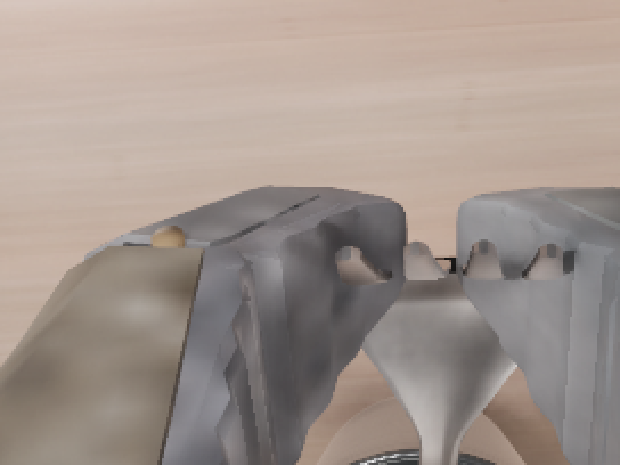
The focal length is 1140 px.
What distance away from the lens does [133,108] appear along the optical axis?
285 millimetres

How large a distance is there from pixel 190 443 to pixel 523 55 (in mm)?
218

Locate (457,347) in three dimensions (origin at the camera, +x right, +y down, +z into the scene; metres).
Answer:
(0.019, 0.015, 0.148)

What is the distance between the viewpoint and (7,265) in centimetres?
29.1

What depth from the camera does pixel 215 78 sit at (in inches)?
11.11

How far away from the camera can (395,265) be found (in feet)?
0.388

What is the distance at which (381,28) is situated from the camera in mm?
277

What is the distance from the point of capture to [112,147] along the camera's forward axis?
0.286m

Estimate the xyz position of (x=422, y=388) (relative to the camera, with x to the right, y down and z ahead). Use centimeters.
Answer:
(1.5, 2.1, 15.3)

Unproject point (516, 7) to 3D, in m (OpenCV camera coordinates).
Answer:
(0.051, -0.055, 0.274)

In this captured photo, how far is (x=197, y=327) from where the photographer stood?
86mm

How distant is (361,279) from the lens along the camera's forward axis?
10.5 centimetres

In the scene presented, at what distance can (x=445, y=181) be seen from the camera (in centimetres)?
28.0
